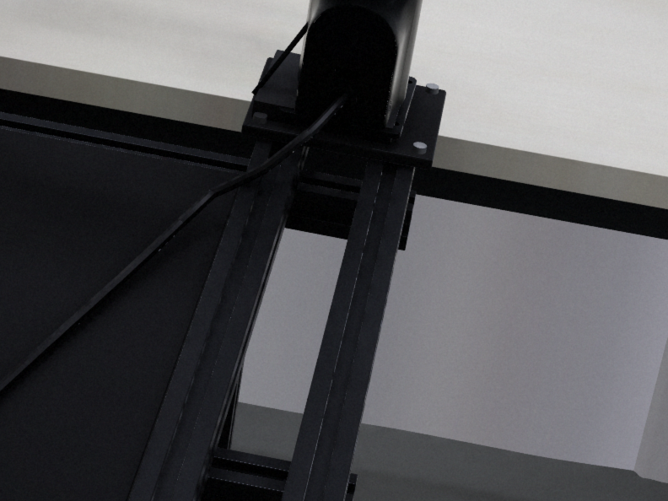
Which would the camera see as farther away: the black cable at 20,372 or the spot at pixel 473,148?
The spot at pixel 473,148.

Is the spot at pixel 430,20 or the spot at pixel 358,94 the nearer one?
The spot at pixel 358,94.

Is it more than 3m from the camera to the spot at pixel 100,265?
No.

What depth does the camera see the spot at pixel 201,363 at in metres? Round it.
1.3m.

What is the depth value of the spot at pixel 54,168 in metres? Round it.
1.5m.

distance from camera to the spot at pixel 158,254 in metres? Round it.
1.4m.

